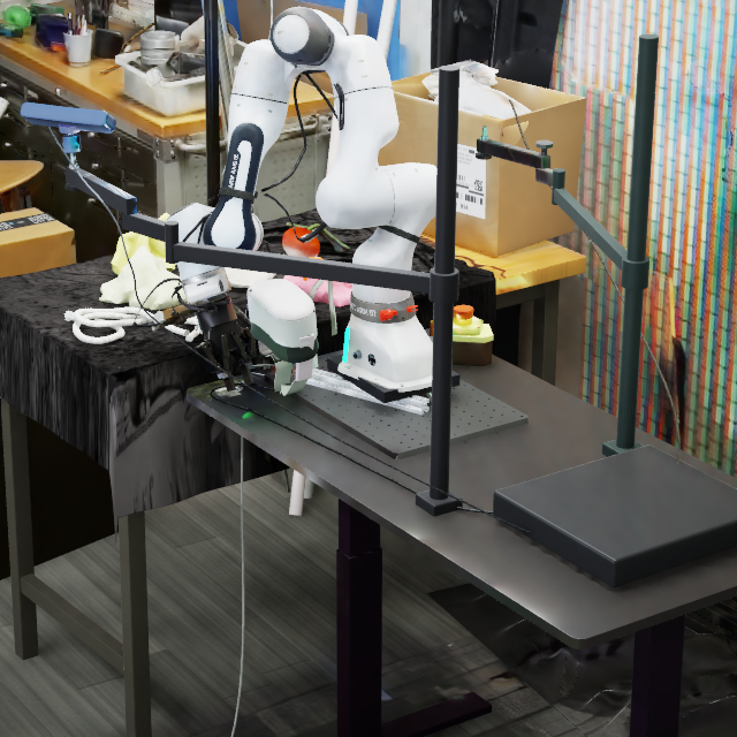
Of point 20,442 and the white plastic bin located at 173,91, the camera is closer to point 20,442.
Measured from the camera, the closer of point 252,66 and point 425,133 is point 252,66.
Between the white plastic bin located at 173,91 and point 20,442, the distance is 1.15 m.
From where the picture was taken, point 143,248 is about 4.68 m away.
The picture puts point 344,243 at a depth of 5.01 m.
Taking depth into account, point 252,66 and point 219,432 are 0.74 m apart.
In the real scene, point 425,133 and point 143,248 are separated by 0.73 m, point to point.
